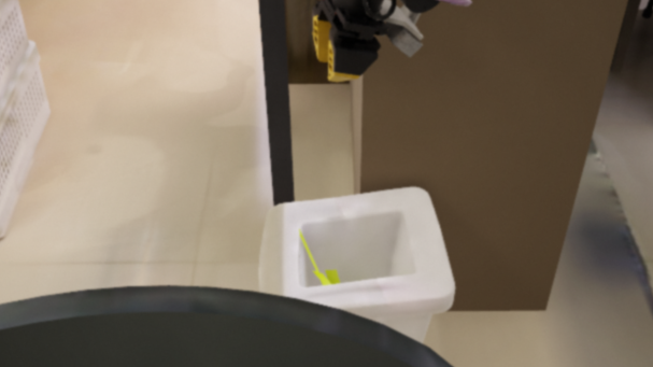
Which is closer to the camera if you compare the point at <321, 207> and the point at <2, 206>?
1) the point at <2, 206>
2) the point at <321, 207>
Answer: 2) the point at <321, 207>
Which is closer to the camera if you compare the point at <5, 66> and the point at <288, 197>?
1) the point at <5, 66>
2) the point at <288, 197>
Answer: 2) the point at <288, 197>
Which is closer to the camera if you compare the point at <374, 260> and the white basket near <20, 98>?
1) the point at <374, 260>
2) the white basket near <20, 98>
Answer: 1) the point at <374, 260>
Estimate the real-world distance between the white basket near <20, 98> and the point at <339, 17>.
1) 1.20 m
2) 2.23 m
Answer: 1) 1.20 m
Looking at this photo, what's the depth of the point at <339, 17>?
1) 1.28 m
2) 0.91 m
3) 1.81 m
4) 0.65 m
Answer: 2) 0.91 m
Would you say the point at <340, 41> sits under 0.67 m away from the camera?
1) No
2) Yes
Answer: 1) No
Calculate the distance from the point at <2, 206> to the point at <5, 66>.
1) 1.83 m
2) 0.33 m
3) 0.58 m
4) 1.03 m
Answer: 2) 0.33 m
